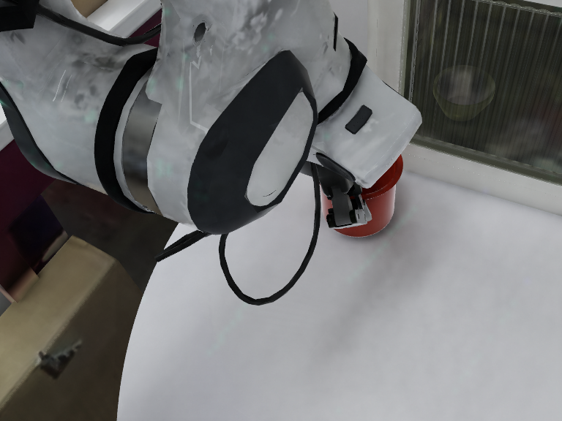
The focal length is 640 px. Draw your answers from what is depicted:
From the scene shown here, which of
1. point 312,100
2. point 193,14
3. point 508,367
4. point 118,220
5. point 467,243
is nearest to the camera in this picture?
point 193,14

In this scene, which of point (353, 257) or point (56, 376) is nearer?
point (353, 257)

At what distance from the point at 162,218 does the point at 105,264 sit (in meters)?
0.646

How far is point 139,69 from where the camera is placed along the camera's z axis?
35.1 centimetres

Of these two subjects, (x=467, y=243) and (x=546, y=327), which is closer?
(x=546, y=327)

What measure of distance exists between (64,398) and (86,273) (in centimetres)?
20.4

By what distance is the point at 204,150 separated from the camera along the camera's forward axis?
328 mm

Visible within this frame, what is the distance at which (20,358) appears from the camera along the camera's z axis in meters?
0.958

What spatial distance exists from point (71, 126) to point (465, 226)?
1.510 ft

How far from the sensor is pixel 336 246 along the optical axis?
69.3 centimetres

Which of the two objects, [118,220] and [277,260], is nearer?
[277,260]

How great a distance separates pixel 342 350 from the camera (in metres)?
0.622

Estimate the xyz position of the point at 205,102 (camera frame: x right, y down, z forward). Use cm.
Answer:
(-3.8, -5.5, 33.0)

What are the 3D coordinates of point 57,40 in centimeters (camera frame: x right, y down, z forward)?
(-12.6, -9.6, 36.3)

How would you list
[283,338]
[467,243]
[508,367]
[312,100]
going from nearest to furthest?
[312,100] < [508,367] < [283,338] < [467,243]

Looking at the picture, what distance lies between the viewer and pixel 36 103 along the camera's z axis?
1.208 feet

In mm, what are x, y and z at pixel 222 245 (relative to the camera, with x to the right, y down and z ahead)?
(-43, 26, 472)

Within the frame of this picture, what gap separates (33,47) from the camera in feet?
1.146

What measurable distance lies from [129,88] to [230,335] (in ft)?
1.159

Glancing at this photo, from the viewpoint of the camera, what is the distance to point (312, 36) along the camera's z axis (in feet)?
1.212

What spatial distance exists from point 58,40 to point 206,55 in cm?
9.7

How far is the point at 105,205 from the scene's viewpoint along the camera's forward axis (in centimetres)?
173.0

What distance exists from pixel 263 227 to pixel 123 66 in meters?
0.377
